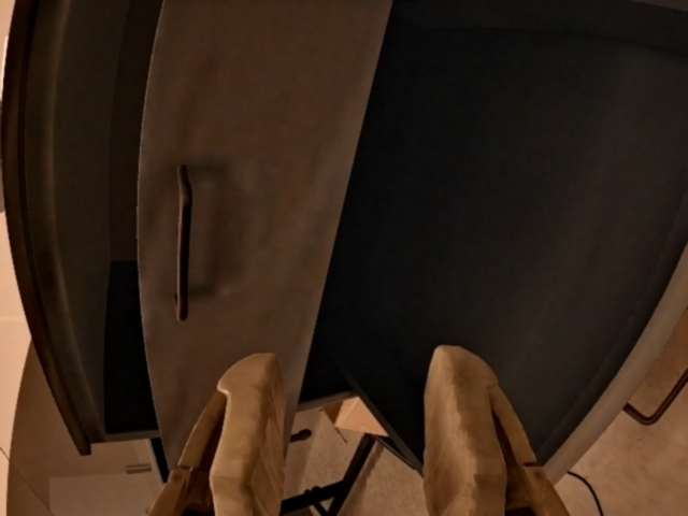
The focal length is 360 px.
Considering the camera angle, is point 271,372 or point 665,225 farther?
point 665,225

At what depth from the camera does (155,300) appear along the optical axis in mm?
225

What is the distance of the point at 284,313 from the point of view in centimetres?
29.0

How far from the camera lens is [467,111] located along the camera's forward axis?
421 mm

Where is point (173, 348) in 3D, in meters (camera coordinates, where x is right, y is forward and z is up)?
(-0.133, 0.250, -0.071)

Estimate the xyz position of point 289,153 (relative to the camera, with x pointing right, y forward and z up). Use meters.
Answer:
(-0.036, 0.228, 0.070)

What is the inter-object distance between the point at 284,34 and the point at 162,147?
0.330 feet

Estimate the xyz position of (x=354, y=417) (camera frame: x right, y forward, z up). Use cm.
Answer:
(2.5, 81.7, -39.4)

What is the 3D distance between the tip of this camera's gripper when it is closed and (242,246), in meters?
0.166

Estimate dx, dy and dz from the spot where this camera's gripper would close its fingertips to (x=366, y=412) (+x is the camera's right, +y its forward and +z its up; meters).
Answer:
(0.050, 0.695, -0.333)

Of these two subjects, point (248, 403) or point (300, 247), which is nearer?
point (248, 403)

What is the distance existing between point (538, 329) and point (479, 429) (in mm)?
346

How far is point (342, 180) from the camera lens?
0.846ft

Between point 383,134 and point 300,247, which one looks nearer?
point 300,247

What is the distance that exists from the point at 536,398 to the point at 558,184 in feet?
0.791

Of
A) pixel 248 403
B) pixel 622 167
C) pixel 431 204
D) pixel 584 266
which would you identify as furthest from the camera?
pixel 431 204

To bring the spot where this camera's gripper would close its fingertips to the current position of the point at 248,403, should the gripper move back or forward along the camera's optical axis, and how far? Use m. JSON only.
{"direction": "back", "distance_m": 0.025}

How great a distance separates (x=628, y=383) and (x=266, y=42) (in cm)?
31.9

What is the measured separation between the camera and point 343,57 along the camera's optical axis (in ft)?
0.695

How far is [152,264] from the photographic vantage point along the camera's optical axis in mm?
213

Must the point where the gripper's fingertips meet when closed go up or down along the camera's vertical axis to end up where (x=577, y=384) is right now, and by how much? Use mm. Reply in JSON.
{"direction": "down", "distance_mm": 98}

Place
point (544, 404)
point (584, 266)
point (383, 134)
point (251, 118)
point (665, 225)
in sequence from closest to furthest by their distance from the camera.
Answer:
1. point (251, 118)
2. point (665, 225)
3. point (584, 266)
4. point (544, 404)
5. point (383, 134)

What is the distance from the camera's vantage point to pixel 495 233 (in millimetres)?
400

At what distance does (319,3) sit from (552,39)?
289 millimetres

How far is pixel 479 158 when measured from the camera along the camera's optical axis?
0.412 m

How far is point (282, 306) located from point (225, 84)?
175 mm

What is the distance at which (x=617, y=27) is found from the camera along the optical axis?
0.209 m
